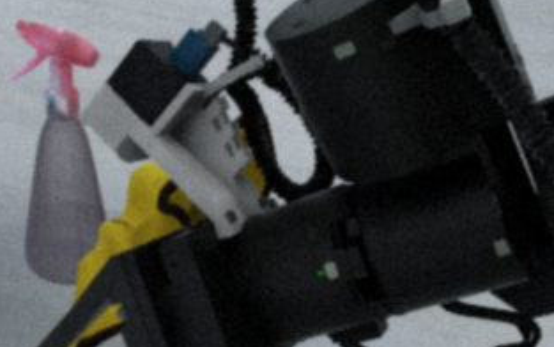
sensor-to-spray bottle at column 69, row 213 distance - 753 mm.
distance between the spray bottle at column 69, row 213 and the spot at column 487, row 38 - 557 mm.
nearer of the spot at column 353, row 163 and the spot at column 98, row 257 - The spot at column 353, row 163.
